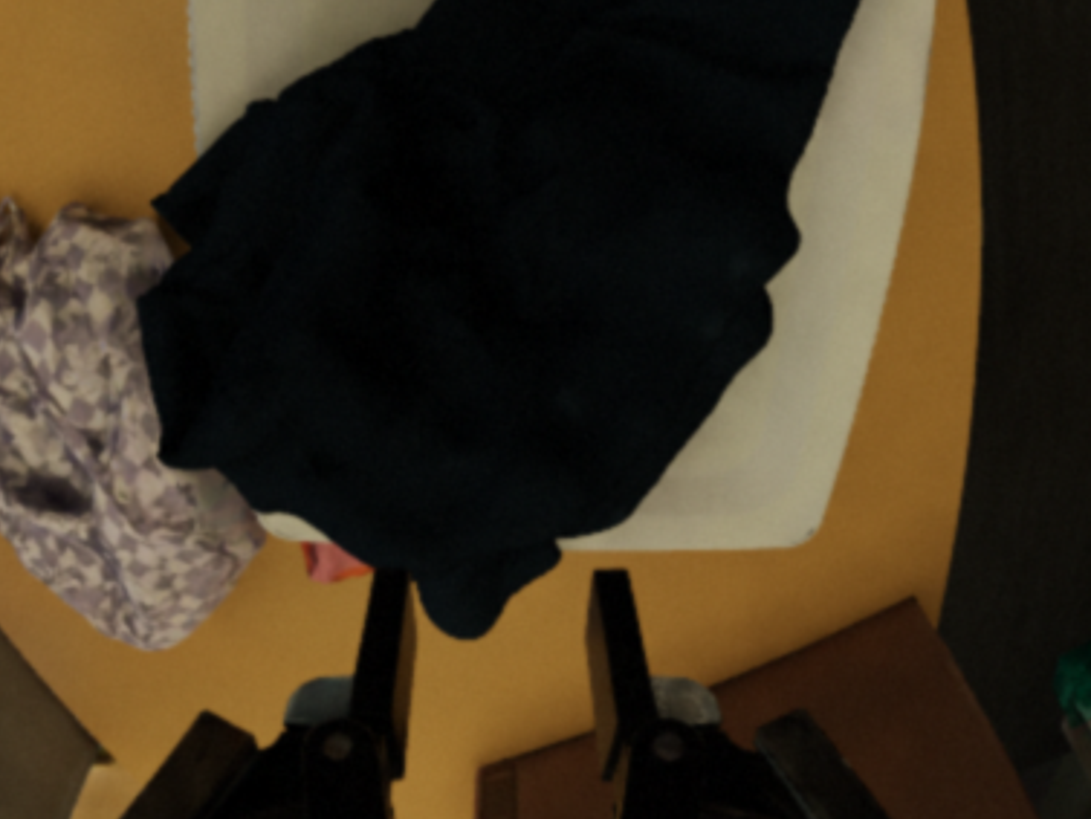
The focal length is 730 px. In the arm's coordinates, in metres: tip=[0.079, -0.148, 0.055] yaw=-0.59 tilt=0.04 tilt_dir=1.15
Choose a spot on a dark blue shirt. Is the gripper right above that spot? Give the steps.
Dark blue shirt: at (528, 160)
Going straight down, the gripper lands at: (502, 458)
Offset right in the image ~ 0.007 m
Offset up in the image ~ 0.070 m
Image right, in the arm's axes = (cos(yaw), sin(yaw)) = (cos(-0.59), sin(-0.59)) = (0.831, -0.556)
Image up, in the arm's axes = (-sin(yaw), cos(yaw)) = (0.556, 0.831)
Move = offset right * image right + offset up * image up = 0.007 * (0.831, -0.556) + 0.070 * (0.556, 0.831) = (0.045, 0.054) m
Goal = tip + move = (0.079, -0.148) + (0.045, 0.054) = (0.124, -0.094) m
Distance to move = sqrt(0.045**2 + 0.054**2) = 0.070 m
Lined up (within 0.02 m)? 0.070 >= 0.02, so no
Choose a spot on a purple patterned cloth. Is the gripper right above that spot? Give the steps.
Purple patterned cloth: at (18, 386)
Going straight down, the gripper lands at: (502, 458)
Offset right in the image ~ -0.275 m
Offset up in the image ~ -0.052 m, ignoring height (the point only appears above the landing spot because of the viewpoint)
Image right, in the arm's axes = (cos(yaw), sin(yaw)) = (cos(-0.59), sin(-0.59)) = (0.831, -0.556)
Image up, in the arm's axes = (-sin(yaw), cos(yaw)) = (0.556, 0.831)
Move = offset right * image right + offset up * image up = -0.275 * (0.831, -0.556) + (-0.052) * (0.556, 0.831) = (-0.257, 0.110) m
Goal = tip + move = (0.079, -0.148) + (-0.257, 0.110) = (-0.178, -0.038) m
Distance to move = sqrt((-0.257)**2 + 0.110**2) = 0.280 m
Lined up (within 0.02 m)? 0.280 >= 0.02, so no
